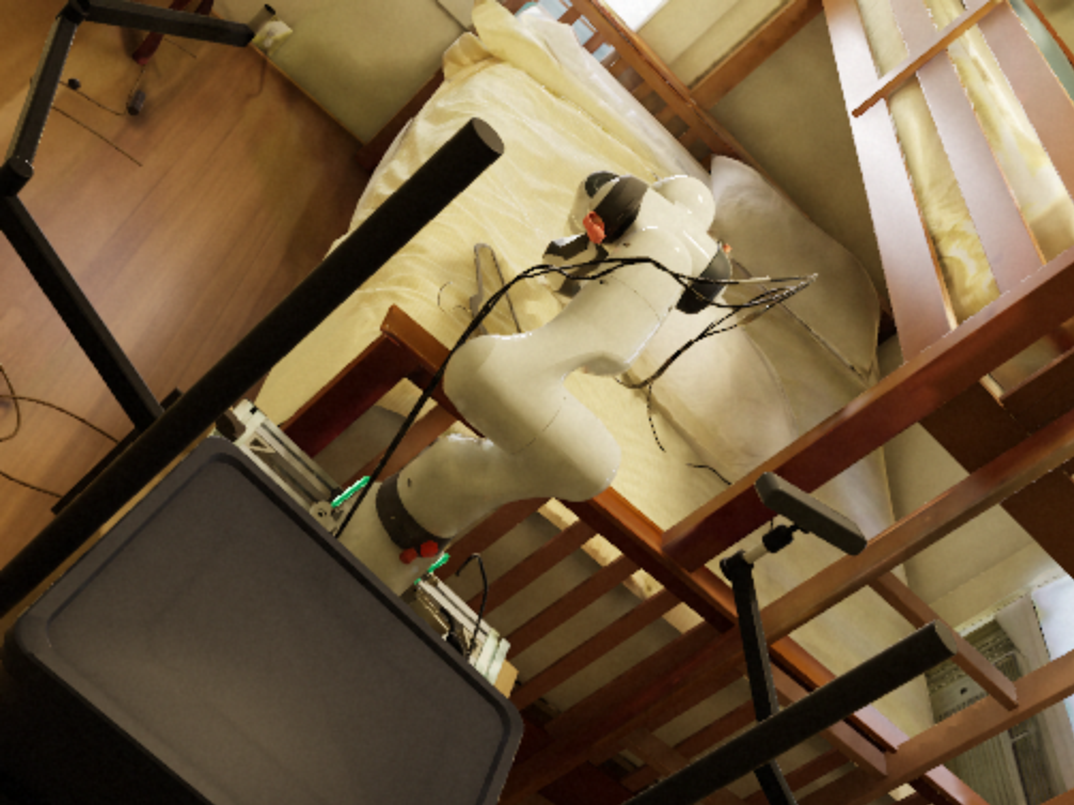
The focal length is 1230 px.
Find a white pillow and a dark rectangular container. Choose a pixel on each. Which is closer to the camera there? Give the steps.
White pillow: pixel (765, 240), depth: about 351.2 cm
Dark rectangular container: pixel (332, 756), depth: about 125.0 cm
Depths: 125.0 < 351.2
Answer: dark rectangular container
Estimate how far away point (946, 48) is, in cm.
257.2
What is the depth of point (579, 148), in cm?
298.8
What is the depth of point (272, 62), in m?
3.75
